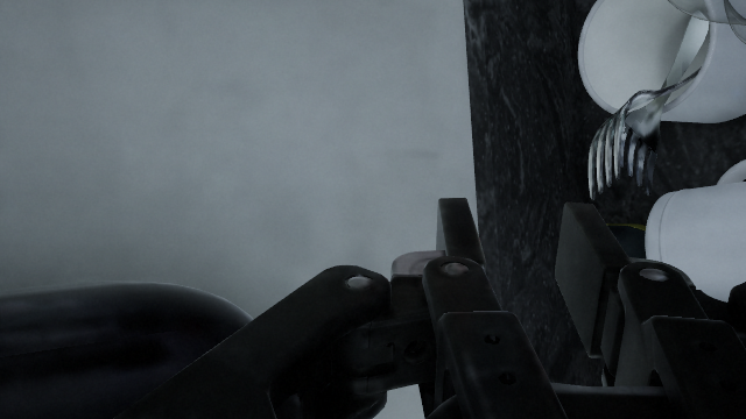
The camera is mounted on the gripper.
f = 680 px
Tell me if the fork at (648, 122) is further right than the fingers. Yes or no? Yes
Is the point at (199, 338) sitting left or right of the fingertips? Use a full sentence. To grasp the point at (199, 338), the jaws have to slide left.
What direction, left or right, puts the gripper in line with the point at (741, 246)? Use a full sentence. In the photo, the point at (741, 246) is found to the right of the gripper.
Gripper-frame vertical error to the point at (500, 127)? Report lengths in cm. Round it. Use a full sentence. The up/down offset of the point at (500, 127) from the tool axis, in the gripper's frame, is 5 cm down.
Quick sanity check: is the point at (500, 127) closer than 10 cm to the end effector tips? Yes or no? No
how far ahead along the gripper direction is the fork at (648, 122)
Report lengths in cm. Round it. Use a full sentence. The gripper's remaining advance to be level with the fork at (648, 122) is 17 cm.
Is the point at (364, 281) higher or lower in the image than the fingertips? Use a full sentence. The point at (364, 281) is lower in the image.
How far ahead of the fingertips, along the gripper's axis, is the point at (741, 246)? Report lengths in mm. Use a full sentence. The forward offset of the point at (741, 246) from the gripper's fingertips along the gripper's pointing direction is 154 mm.
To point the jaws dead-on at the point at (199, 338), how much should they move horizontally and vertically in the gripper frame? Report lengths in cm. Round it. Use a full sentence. To center the point at (199, 338) on the tool axis, the gripper moves 9 cm left and 4 cm down.
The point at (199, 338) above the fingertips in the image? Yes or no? No.
